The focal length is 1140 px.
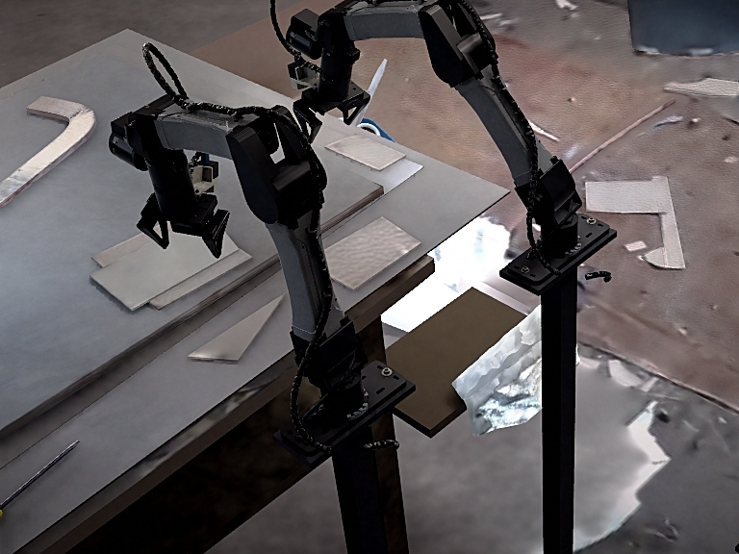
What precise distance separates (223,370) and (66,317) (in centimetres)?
30.8

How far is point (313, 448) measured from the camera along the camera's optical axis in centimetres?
160.9

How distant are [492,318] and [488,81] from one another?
802 millimetres

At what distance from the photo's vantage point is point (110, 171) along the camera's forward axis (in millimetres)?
2254

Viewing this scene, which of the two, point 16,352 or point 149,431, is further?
point 16,352

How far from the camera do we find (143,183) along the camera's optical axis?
2.208m

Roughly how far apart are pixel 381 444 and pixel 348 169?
0.754 meters

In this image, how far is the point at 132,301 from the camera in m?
1.901

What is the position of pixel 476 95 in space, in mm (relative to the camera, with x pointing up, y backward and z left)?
(289, -1818, -171)

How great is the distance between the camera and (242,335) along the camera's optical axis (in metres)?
1.839

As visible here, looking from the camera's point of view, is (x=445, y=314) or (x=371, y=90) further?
(x=371, y=90)

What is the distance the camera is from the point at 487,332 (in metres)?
2.465

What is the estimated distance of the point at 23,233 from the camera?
6.924ft

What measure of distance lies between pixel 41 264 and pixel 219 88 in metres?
0.682

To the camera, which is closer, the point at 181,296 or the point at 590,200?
the point at 181,296

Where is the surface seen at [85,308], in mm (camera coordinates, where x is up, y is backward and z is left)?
(-52, -1913, 476)

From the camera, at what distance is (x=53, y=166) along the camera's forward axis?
90.07 inches
